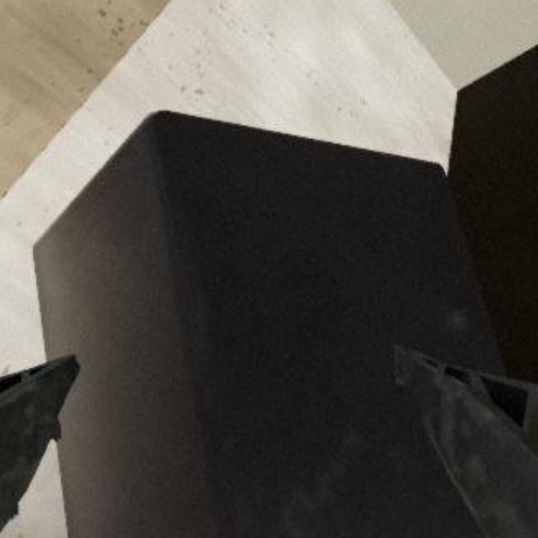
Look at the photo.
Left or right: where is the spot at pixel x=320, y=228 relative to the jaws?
right
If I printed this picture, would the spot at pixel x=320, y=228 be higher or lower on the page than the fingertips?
higher
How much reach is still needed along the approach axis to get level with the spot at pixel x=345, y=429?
11 mm
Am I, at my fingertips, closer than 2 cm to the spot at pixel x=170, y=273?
no
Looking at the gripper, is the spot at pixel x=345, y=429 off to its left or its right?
right
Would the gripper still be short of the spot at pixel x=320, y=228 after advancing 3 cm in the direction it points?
yes
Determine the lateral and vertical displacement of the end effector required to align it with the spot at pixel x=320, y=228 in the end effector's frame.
29 mm to the right, then 33 mm up
